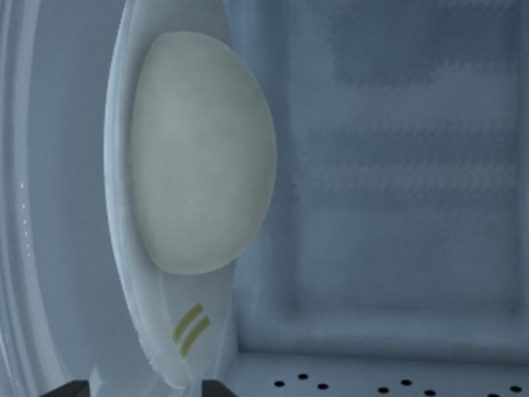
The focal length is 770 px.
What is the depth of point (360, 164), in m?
0.403
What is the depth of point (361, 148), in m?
0.401
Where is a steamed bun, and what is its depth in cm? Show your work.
Location: (182, 202)
Edges: (203, 34), (203, 272)
Size in pixels = 272 - 34 = 238 px
Physical size ~ 8.1 cm
Depth = focal length * physical size / size in pixels = 770 * 8.1 / 238 = 26.2 cm
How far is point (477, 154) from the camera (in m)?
0.388
